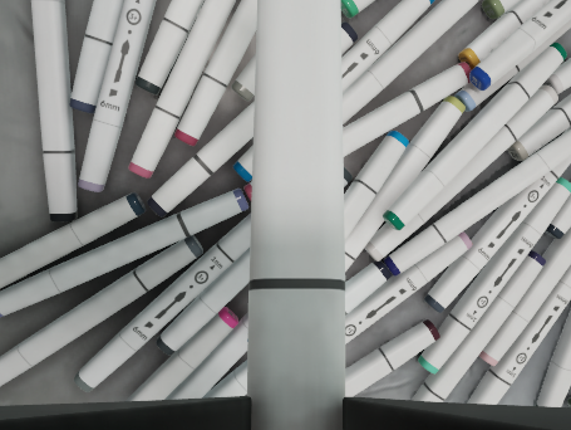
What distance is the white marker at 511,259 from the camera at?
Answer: It's 333 millimeters away.
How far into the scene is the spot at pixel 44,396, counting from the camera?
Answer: About 325 millimeters.
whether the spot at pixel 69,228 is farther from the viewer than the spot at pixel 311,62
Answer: Yes.
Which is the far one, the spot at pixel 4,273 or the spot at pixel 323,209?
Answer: That would be the spot at pixel 4,273.
